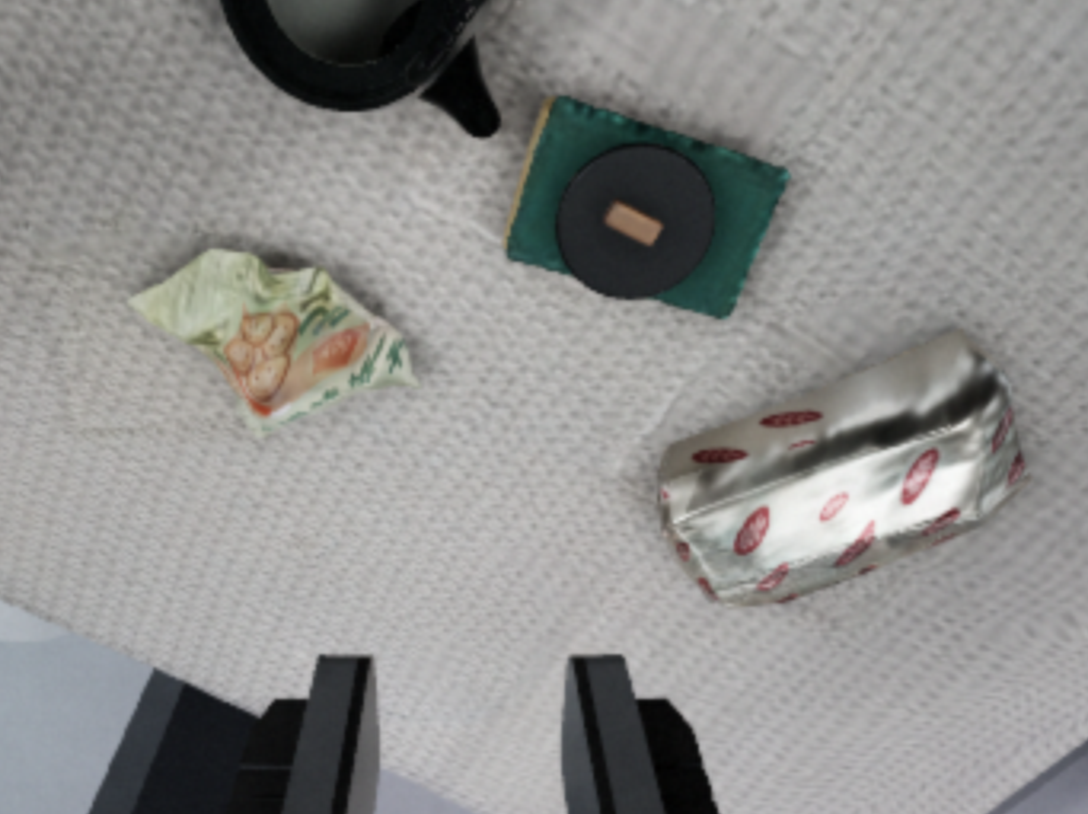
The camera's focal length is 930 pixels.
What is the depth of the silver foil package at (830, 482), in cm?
38.6
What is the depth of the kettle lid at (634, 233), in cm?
34.5
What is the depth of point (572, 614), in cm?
48.8
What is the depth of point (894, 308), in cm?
39.6
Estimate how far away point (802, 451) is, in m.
0.401
